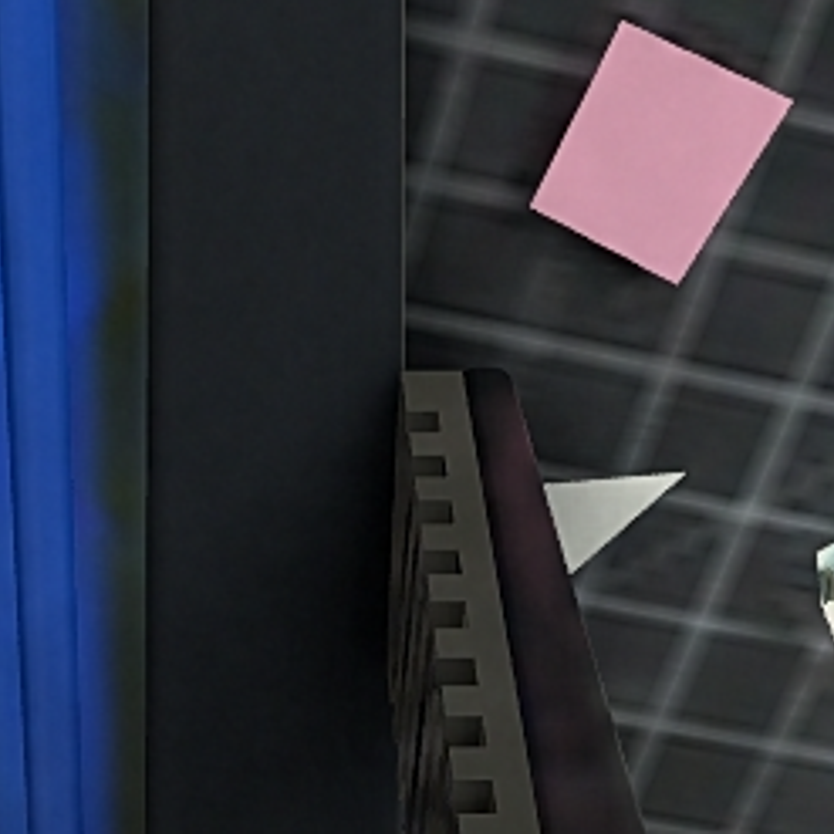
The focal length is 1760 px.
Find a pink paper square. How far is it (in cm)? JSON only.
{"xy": [660, 106], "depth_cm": 11.3}
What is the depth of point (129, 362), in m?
0.115
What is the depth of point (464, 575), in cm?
10.2
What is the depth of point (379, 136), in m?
0.110
